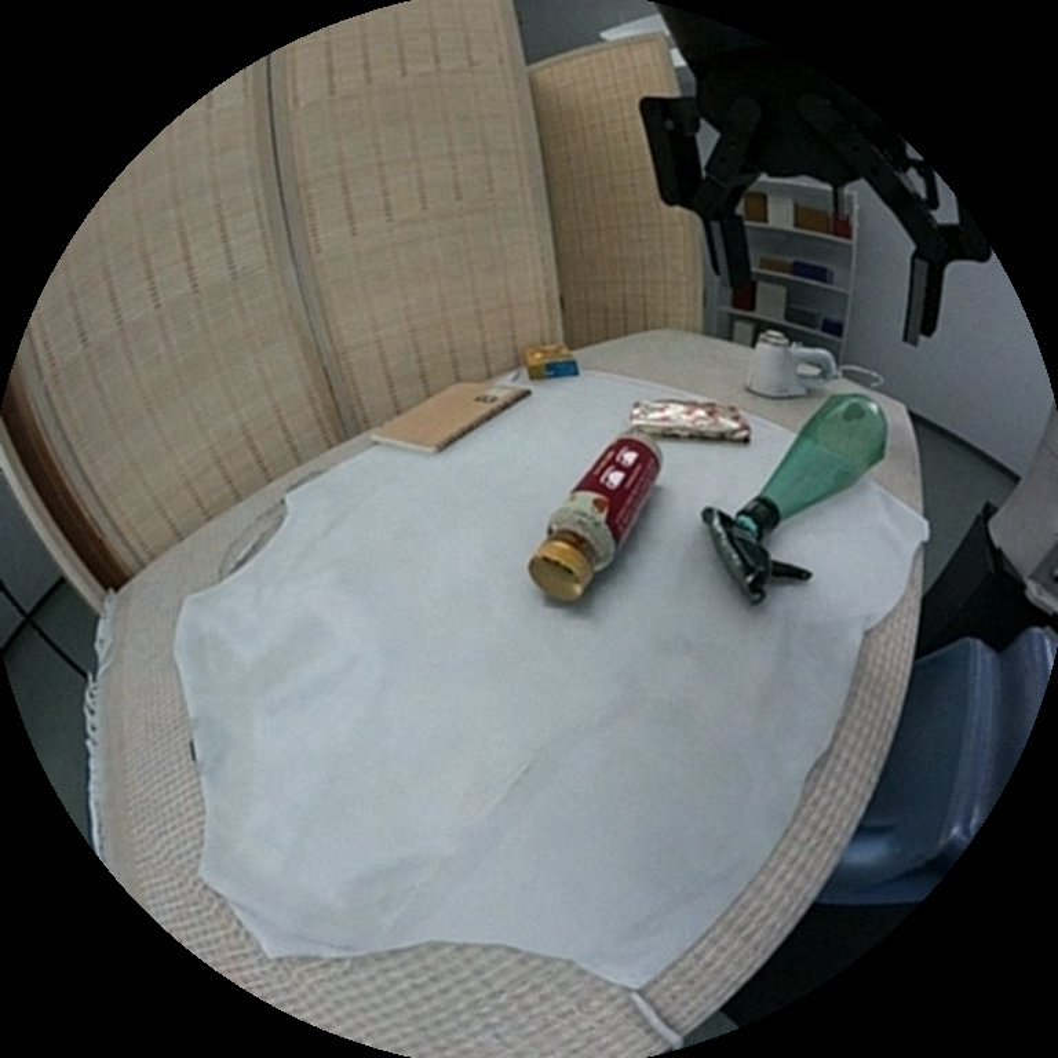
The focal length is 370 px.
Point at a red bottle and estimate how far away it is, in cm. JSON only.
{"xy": [606, 502], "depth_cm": 25.4}
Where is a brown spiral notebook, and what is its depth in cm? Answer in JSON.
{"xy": [447, 422], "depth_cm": 49.7}
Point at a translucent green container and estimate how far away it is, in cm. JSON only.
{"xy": [838, 455], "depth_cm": 25.4}
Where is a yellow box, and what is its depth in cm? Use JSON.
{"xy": [559, 365], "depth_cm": 59.6}
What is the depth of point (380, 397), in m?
0.637
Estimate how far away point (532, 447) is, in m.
0.429
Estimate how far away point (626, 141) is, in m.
0.598
